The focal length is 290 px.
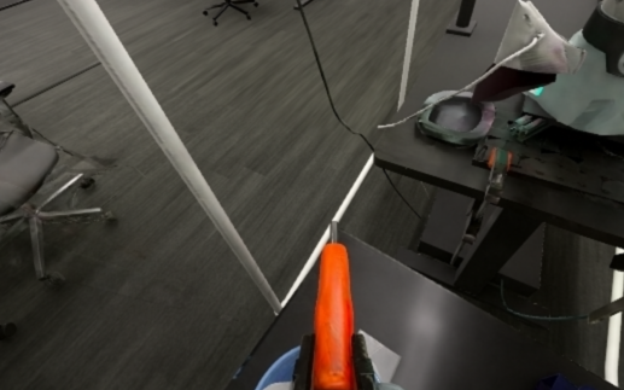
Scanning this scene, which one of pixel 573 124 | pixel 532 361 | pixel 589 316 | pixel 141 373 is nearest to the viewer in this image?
pixel 532 361

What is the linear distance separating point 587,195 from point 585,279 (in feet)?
4.006

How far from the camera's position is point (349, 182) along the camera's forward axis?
165.8 cm

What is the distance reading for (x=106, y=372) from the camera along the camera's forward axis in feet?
4.220

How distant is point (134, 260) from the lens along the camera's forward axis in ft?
5.102

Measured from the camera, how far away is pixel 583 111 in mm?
374

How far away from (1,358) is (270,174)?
1347 mm

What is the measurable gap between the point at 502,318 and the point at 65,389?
1.717 meters

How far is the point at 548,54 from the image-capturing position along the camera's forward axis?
0.985ft

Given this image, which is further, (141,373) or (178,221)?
(178,221)

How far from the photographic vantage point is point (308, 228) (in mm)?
1526

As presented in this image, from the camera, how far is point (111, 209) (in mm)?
1762

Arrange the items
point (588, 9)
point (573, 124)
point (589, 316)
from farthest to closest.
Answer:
point (588, 9)
point (589, 316)
point (573, 124)

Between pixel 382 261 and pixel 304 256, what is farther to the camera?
pixel 304 256

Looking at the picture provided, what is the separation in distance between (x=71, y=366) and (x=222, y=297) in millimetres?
602

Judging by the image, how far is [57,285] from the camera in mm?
1511

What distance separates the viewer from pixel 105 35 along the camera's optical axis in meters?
0.354

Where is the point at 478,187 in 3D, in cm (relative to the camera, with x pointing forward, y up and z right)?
(40.7, 1.4, 24.5)

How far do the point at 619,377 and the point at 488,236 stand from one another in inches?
33.51

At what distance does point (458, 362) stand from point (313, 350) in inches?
9.93

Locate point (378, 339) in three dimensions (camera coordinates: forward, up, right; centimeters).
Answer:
(32.8, -15.2, 7.5)

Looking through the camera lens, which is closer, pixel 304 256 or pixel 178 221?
pixel 304 256

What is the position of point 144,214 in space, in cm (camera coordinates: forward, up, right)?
(171.3, -8.6, -91.2)
